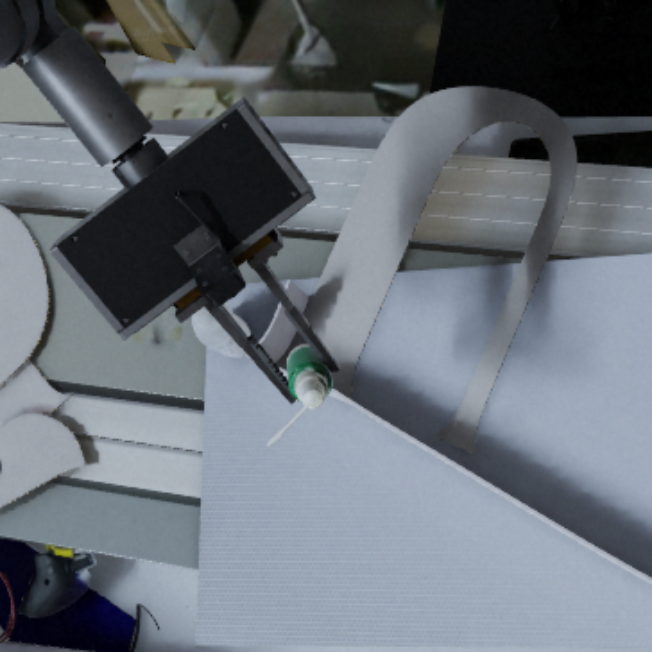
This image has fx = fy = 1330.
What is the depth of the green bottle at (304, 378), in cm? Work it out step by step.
Physical size ≈ 2.9 cm
Endpoints: (290, 390), (324, 363)
Size in the image = √((324 - 290)² + (390 - 363)²) = 43 px
Depth = focal length × physical size / size in the image = 1330 × 2.9 / 43 = 89.7 cm
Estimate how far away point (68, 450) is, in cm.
113.9
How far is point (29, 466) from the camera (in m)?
1.143
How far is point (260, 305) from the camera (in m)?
1.132
